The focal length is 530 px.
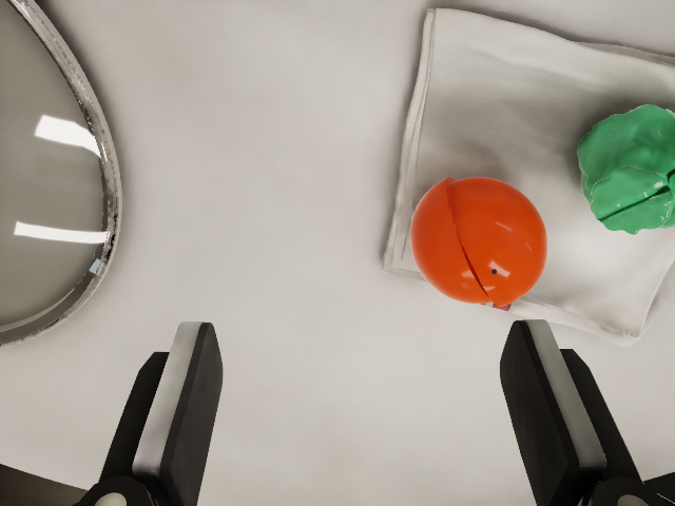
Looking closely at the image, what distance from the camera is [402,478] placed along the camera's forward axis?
0.392 metres

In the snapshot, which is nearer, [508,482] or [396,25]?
[396,25]

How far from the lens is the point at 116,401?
0.350 meters

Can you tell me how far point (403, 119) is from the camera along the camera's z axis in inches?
9.67

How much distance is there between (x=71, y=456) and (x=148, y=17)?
0.316 metres

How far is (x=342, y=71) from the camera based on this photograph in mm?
234

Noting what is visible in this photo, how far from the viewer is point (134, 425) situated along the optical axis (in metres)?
0.101

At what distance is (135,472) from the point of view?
0.091m

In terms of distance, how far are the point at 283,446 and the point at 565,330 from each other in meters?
0.206

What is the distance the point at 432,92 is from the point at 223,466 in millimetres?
303

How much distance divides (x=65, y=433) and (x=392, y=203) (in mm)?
284

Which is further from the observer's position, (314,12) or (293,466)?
(293,466)

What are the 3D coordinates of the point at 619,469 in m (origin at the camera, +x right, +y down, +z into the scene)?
(0.050, 0.039, 0.094)

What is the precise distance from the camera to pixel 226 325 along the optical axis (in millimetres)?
314

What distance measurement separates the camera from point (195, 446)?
106mm

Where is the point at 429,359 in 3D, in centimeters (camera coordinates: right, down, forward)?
(5.7, 6.7, 32.7)
